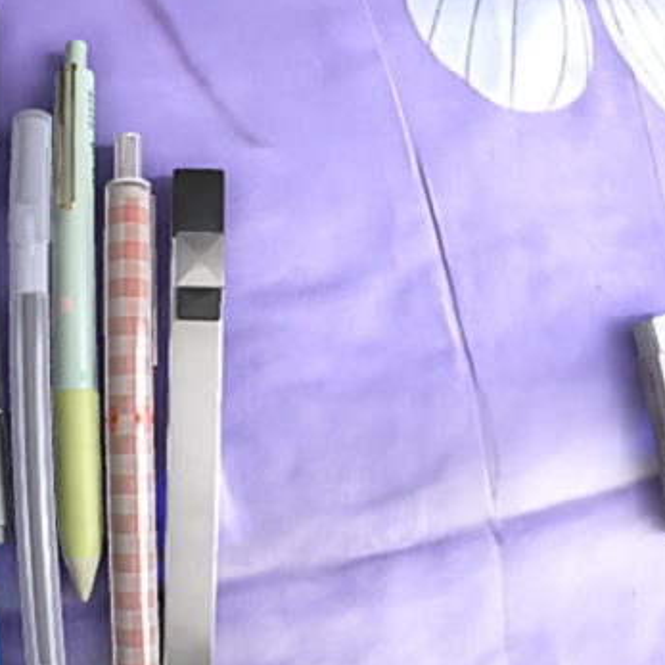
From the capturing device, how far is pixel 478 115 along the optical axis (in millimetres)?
174

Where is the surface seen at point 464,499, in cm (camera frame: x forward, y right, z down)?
(15.6, 3.3, 3.9)

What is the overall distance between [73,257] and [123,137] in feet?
0.103

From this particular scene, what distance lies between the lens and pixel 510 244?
0.556 feet

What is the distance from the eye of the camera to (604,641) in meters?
0.160

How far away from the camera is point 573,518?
16.2cm

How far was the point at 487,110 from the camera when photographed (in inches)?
6.89

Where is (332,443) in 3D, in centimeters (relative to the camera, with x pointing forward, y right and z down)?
(15.1, 0.0, 2.5)

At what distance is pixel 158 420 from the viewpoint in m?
0.143

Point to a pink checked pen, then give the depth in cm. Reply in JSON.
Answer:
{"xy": [137, 393], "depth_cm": 13.4}

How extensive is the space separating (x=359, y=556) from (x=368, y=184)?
0.089m

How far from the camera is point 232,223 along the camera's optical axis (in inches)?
6.06

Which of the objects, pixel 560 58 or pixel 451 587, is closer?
pixel 451 587

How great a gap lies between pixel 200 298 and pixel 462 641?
4.08 inches

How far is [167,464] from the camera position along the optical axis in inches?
5.42

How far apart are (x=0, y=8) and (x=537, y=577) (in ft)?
0.671

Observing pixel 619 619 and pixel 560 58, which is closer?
pixel 619 619
